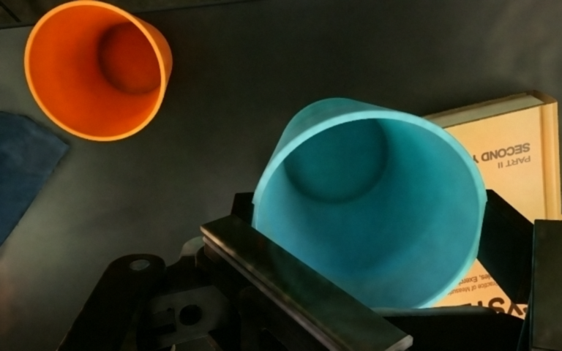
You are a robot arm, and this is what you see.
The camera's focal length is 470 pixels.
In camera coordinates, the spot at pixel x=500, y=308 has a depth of 0.377 m.
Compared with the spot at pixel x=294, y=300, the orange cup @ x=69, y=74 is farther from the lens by 0.220 m.
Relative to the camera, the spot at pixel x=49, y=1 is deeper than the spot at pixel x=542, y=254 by 0.908 m.
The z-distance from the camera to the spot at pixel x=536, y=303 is 0.082 m.
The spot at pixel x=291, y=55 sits 0.347 m from the camera.
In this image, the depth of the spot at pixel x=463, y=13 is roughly 0.340 m.
